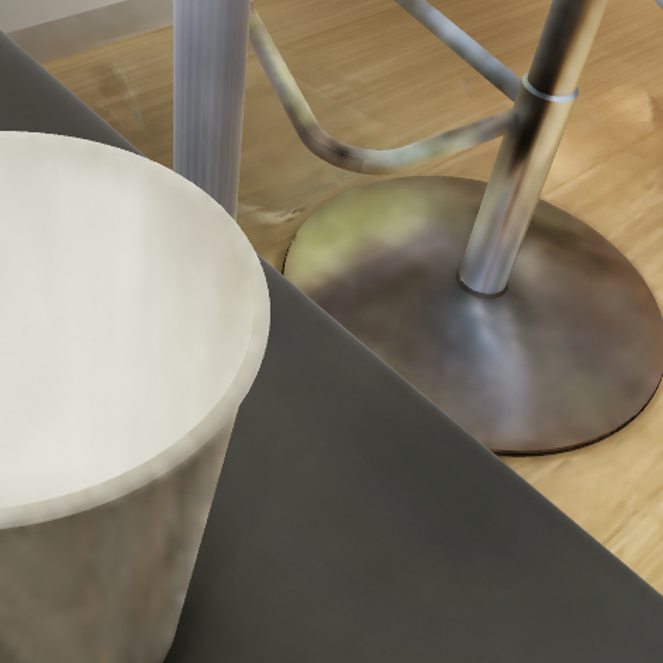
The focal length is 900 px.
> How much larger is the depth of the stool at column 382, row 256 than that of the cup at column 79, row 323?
93.8 cm
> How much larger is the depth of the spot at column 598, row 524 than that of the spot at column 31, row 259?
73.8 cm
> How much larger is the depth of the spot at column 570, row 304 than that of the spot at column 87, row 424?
90.2 cm
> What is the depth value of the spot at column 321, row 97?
143.0 cm
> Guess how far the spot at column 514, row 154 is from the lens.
97.2 cm
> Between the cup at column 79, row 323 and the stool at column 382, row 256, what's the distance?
95.0 cm
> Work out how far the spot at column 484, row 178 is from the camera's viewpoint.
134.1 cm
